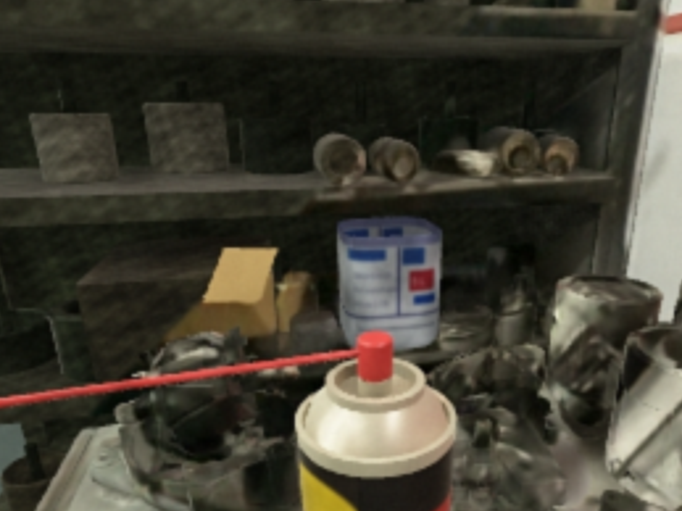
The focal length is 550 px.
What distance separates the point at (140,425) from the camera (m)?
0.427 m or so.
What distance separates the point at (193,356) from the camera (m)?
0.392 m or so.
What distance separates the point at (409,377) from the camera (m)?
0.161 m or so.
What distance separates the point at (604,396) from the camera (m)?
0.389 m or so.
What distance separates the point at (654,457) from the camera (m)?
0.292 m or so.
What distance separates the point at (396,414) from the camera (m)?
0.143 m or so.
